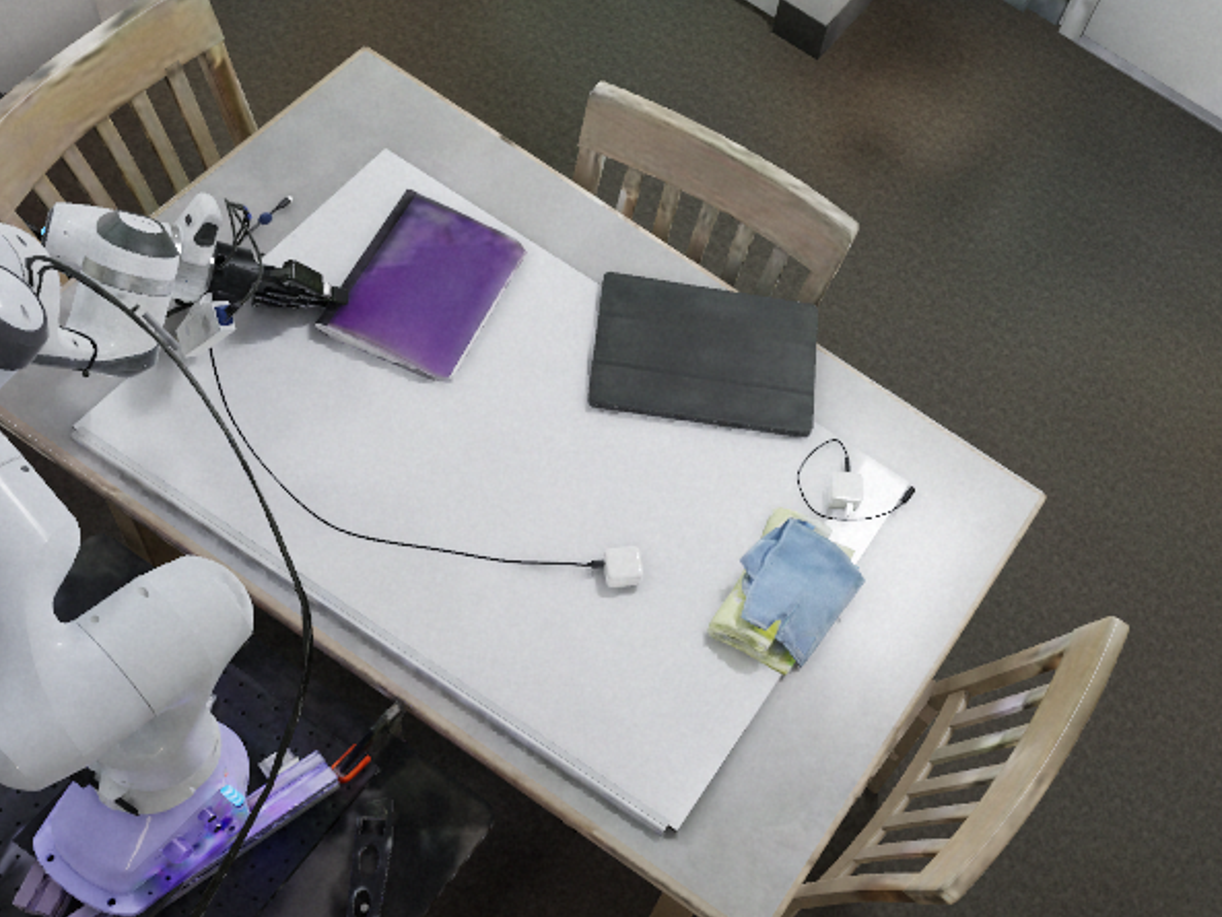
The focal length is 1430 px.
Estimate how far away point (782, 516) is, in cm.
188.6
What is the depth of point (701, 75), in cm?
326.8
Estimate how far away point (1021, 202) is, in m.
3.300
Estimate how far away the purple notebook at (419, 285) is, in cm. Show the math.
Actual size ~ 18.8 cm
Edges: (363, 252), (483, 323)
Apparent size = sqrt((483 - 363)**2 + (323 - 252)**2) = 139 px
Depth = focal length * actual size / apparent size = 1430 * 18.8 / 139 = 193.4 cm
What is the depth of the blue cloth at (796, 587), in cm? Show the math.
Actual size ~ 14.5 cm
Edges: (751, 548), (835, 620)
Apparent size = sqrt((835 - 751)**2 + (620 - 548)**2) = 111 px
Depth = focal length * actual size / apparent size = 1430 * 14.5 / 111 = 186.8 cm
